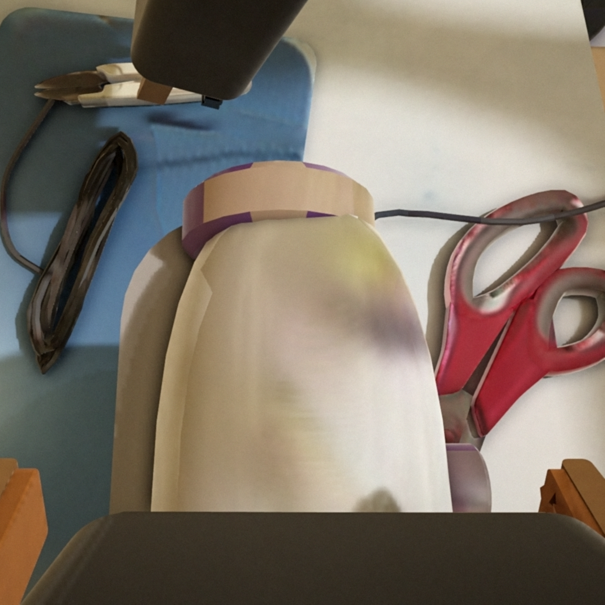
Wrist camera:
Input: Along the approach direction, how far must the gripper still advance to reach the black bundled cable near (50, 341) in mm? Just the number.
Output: 202
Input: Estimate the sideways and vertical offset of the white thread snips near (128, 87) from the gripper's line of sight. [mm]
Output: left by 77; up by 16
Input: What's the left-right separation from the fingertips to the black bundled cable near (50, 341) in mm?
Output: left by 104
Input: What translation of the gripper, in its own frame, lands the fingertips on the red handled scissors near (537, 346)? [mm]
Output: right by 121; down by 87; forward by 201
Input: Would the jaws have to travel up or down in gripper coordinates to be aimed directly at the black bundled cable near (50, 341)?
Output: down
